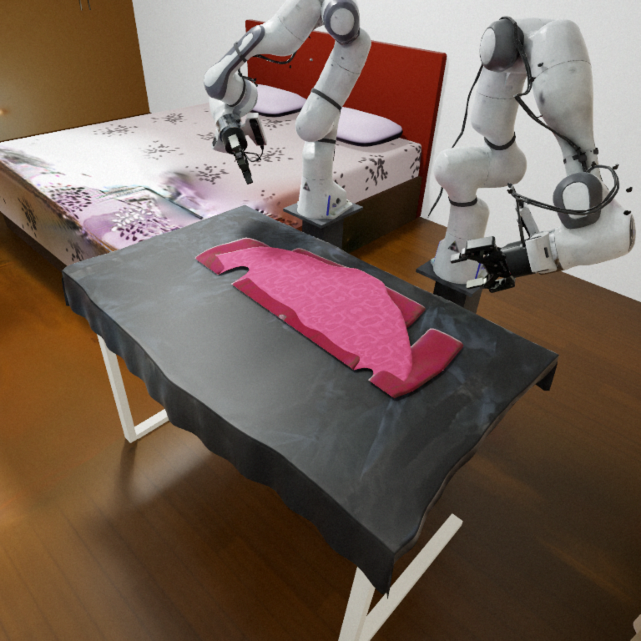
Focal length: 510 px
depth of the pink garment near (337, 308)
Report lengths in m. 1.40
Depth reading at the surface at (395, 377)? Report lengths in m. 1.19
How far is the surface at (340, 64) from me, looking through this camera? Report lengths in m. 1.55
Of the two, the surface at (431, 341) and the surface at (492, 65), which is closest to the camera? surface at (492, 65)
